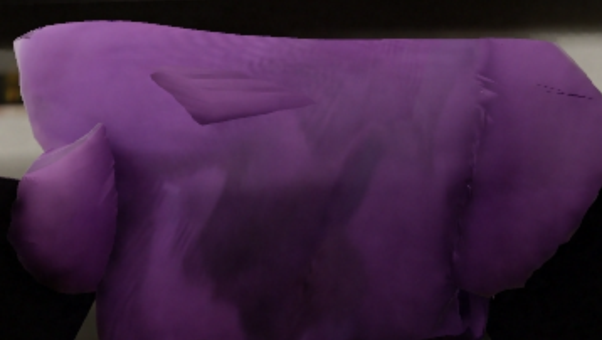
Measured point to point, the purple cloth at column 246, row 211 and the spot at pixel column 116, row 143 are 2.0 cm apart.
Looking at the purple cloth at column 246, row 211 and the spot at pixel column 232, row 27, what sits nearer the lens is the purple cloth at column 246, row 211.
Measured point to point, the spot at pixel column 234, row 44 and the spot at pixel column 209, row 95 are 0.9 cm apart.
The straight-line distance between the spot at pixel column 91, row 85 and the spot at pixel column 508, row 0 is 12.5 cm.
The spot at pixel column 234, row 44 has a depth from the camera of 5.7 cm.
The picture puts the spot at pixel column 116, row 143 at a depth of 5.6 cm.
